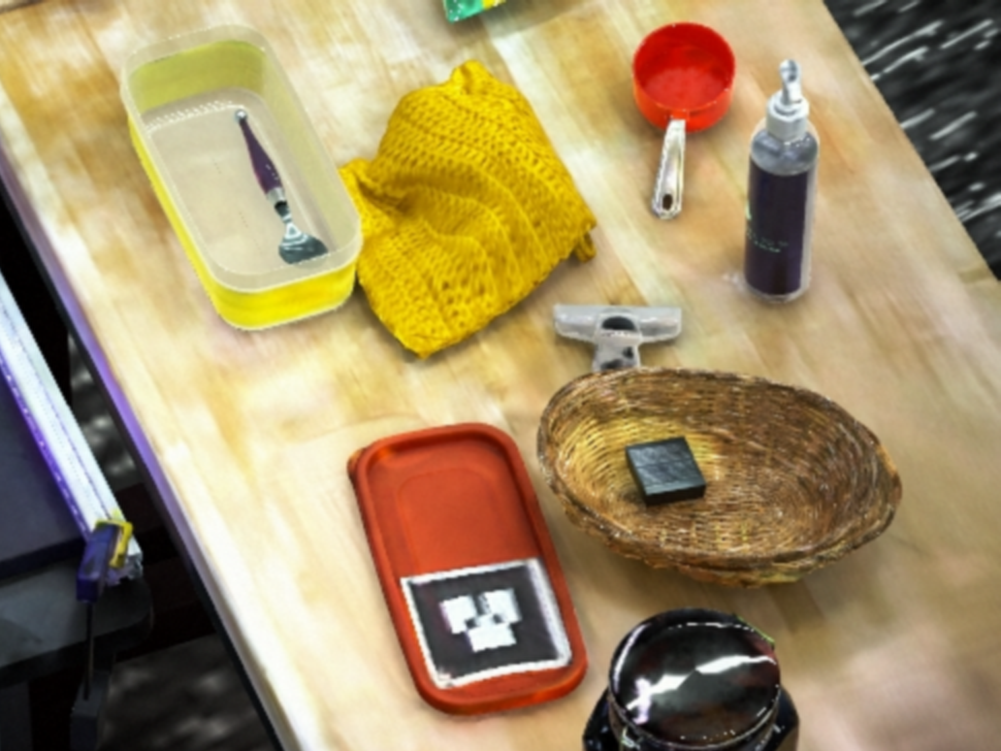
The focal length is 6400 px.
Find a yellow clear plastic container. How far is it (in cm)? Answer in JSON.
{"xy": [192, 128], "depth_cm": 455.2}
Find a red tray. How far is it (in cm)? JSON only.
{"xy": [455, 628], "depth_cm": 424.6}
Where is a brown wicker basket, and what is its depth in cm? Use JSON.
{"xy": [847, 512], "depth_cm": 424.1}
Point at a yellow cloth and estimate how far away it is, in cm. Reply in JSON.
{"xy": [426, 269], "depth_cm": 442.6}
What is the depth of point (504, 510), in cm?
431.4
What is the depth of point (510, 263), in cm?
442.3
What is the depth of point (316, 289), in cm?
440.3
